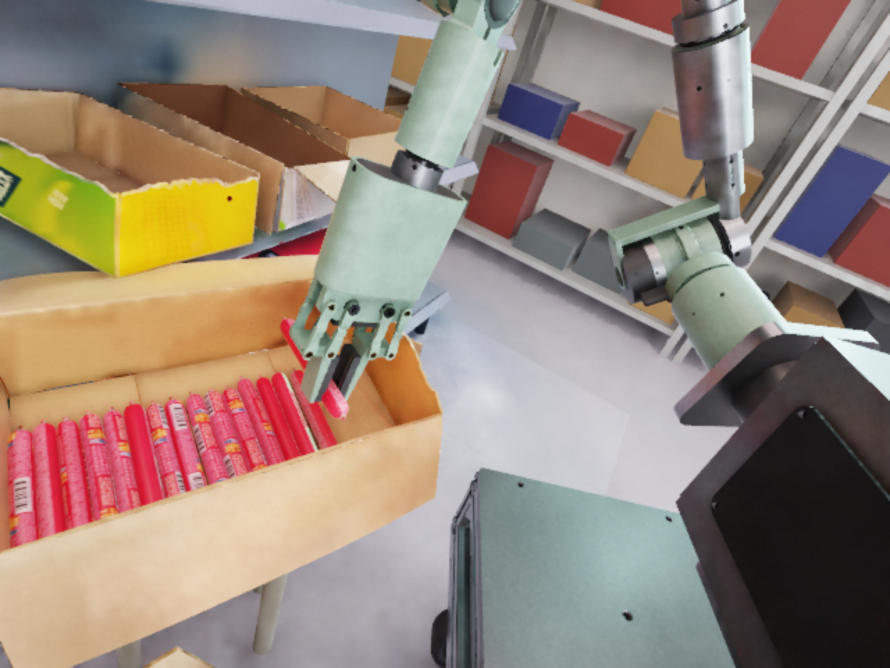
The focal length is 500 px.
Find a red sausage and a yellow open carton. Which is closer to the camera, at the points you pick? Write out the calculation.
Red sausage: pixel (338, 408), depth ≈ 43.4 cm
Yellow open carton: pixel (166, 188), depth ≈ 51.0 cm
Comparison: 43.4 < 51.0
Closer: red sausage
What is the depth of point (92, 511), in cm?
42.4
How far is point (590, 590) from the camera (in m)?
0.596
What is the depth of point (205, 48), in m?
0.831
